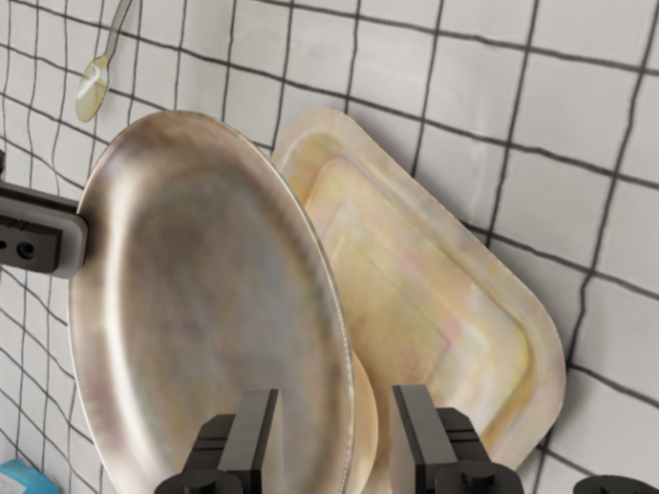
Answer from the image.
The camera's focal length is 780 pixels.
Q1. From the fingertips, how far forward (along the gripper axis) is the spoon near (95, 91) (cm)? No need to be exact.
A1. 41 centimetres

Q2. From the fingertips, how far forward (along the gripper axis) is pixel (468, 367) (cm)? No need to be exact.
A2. 18 centimetres

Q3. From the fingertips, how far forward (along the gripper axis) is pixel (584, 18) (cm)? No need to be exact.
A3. 15 centimetres

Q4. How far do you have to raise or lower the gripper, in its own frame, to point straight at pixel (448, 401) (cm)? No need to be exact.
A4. 7 centimetres down

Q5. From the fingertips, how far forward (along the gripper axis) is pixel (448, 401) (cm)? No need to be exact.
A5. 19 centimetres

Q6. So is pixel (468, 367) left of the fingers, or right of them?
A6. right

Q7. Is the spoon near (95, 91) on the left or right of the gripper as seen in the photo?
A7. left

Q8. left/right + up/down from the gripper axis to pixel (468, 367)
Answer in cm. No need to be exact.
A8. 6 centimetres to the right; 5 centimetres down

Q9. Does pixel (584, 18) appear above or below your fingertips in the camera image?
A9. above

